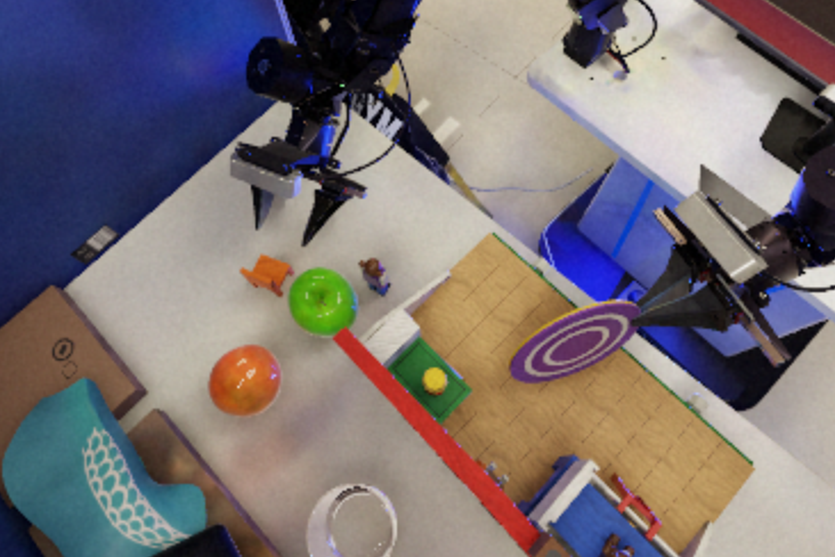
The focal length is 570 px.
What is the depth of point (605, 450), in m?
0.555
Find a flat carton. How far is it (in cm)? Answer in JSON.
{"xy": [14, 359], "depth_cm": 65.5}
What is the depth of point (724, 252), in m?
0.436
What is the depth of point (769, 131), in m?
0.740
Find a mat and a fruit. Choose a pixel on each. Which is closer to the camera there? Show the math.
Mat: at (571, 338), depth ≈ 51.6 cm
Fruit: at (249, 384), depth ≈ 58.2 cm
Compare the depths: 51.6 < 58.2
Closer: mat
